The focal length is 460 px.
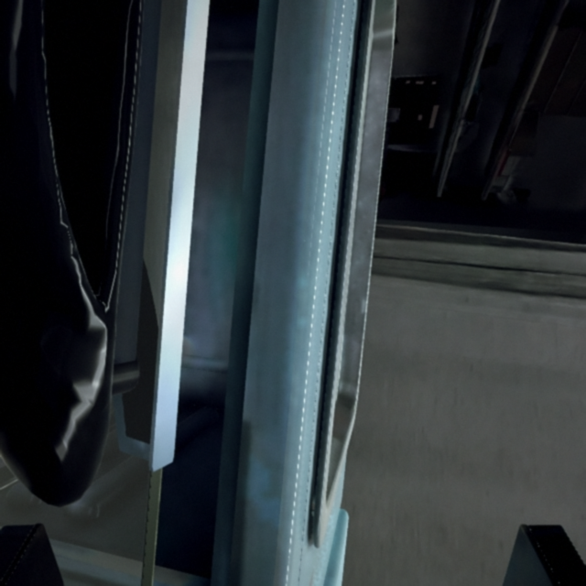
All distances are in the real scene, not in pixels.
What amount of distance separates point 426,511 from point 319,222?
1056 millimetres

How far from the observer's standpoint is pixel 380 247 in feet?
4.349

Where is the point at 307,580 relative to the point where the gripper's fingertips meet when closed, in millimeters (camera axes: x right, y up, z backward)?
(7, -45, -46)

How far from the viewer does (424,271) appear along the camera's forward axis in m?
1.290

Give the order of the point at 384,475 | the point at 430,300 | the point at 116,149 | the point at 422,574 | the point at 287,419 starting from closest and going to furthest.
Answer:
1. the point at 116,149
2. the point at 287,419
3. the point at 422,574
4. the point at 384,475
5. the point at 430,300

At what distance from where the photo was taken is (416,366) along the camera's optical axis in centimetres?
116.0

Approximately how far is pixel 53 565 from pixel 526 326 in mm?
1265

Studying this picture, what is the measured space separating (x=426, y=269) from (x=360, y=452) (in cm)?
53.8

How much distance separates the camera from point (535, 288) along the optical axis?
1230 mm

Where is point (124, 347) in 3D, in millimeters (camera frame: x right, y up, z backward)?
(-27, -9, -73)

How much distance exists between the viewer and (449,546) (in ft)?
3.147

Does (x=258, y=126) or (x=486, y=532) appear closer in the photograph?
(x=258, y=126)

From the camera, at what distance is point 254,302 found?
107mm

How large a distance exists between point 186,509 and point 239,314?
8.4 centimetres

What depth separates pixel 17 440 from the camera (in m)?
0.059

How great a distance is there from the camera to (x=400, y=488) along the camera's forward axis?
3.362ft

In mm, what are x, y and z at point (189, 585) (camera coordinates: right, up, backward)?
(-28, -80, -125)

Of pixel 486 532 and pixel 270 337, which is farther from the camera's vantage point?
pixel 486 532

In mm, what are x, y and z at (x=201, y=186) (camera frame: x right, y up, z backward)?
(-53, 62, -268)

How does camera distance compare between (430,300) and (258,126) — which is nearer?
(258,126)

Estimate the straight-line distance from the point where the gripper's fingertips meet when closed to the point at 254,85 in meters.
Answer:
0.098

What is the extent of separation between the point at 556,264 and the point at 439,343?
15.21 inches

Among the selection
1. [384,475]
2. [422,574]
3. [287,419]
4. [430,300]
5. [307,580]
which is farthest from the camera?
[430,300]

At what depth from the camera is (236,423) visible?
0.389 feet

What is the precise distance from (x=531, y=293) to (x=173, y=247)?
52.40 inches

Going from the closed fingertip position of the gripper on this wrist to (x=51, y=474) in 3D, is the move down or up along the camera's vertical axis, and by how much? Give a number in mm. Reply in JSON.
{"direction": "up", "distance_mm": 19}

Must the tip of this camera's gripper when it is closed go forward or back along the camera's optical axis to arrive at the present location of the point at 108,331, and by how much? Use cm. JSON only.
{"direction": "back", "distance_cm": 3.1}
